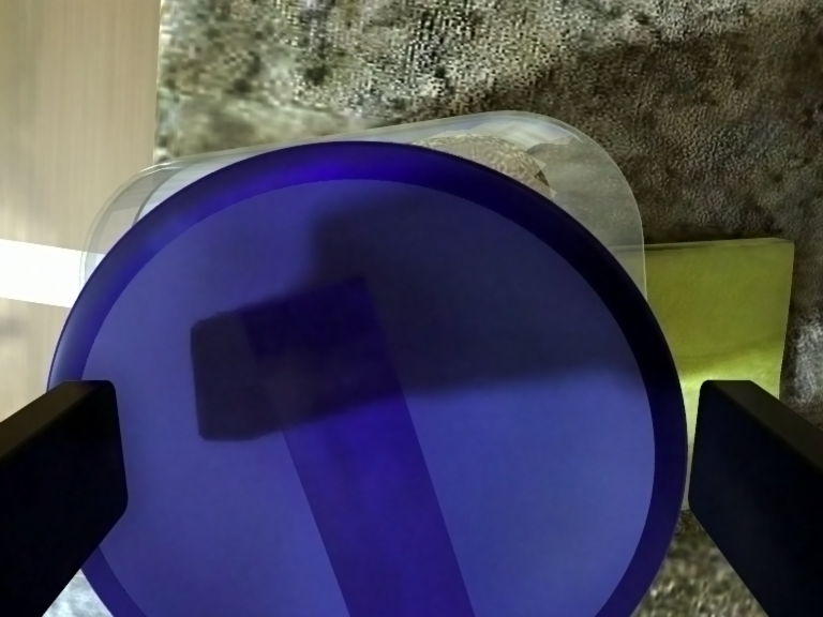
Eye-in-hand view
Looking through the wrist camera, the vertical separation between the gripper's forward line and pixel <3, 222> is 6 millimetres up.
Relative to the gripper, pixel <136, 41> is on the left.
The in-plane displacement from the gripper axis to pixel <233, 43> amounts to 71 millimetres left and 88 millimetres up.
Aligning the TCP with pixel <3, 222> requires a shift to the left.
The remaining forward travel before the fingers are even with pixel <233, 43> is 174 millimetres.
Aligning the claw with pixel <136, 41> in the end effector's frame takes 148 millimetres left and 104 millimetres up.
